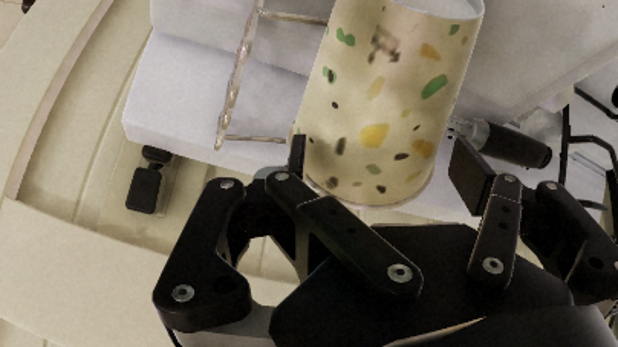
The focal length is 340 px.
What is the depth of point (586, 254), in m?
0.07
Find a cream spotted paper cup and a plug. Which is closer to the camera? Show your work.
Cream spotted paper cup: at (375, 32), depth ≈ 11.5 cm
Plug: at (150, 202), depth ≈ 22.9 cm
Depths: 11.5 < 22.9
Closer: cream spotted paper cup
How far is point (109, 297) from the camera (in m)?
0.20
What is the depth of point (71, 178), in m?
0.24
